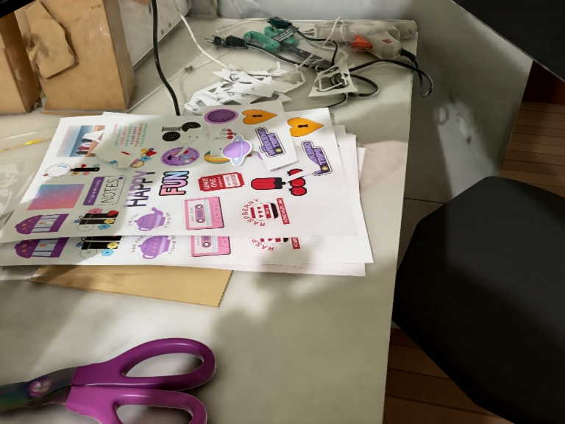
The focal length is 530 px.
depth check: point x=401, y=404 beyond the brown board at x=142, y=280?
yes
How far away from the viewer does the white glue gun at x=381, y=32 sit? (in centimetres) Number only.
77.3
Which one is closer up, the purple handled scissors at x=93, y=391 or point x=268, y=47?
purple handled scissors at x=93, y=391
